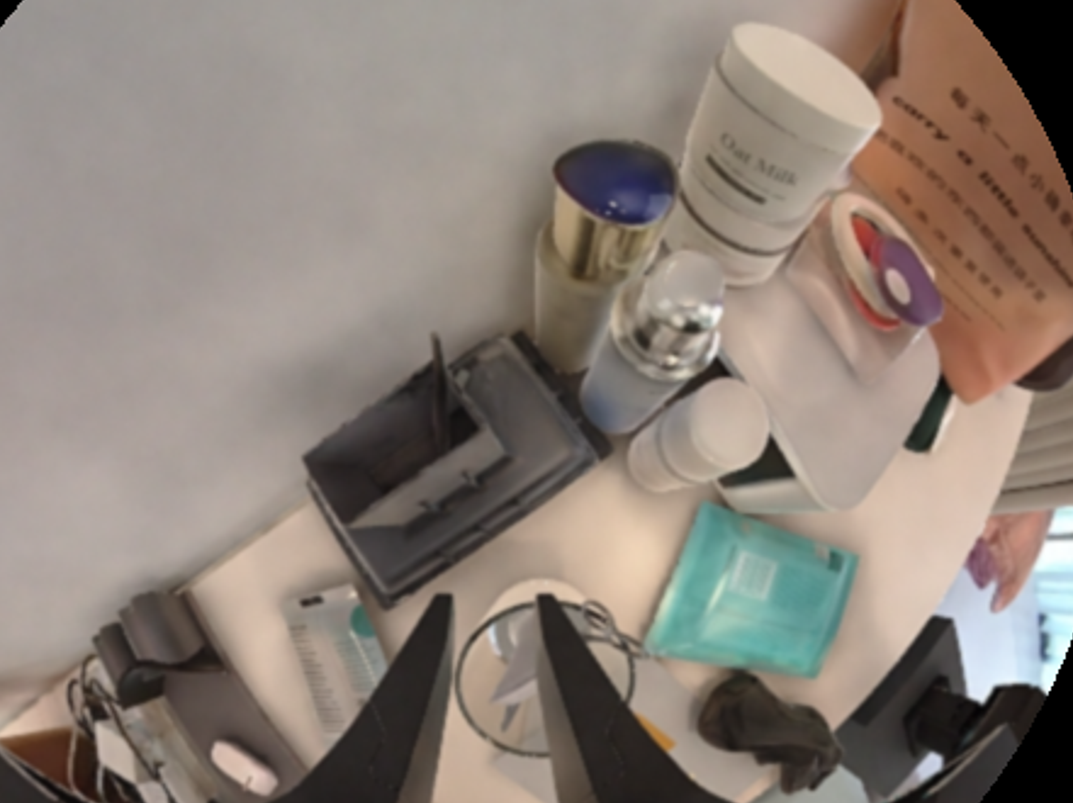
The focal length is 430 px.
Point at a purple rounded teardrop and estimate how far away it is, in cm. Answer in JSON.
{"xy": [911, 290], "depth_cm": 12.7}
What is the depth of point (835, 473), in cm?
15.4
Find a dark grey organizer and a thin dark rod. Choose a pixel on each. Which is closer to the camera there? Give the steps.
Dark grey organizer: pixel (427, 517), depth ≈ 21.6 cm
Thin dark rod: pixel (436, 368), depth ≈ 13.9 cm
Comparison: 13.9 < 21.6
Answer: thin dark rod
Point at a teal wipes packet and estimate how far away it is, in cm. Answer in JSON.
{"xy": [791, 594], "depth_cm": 22.0}
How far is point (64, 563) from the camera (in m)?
0.146
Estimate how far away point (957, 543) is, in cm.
21.4
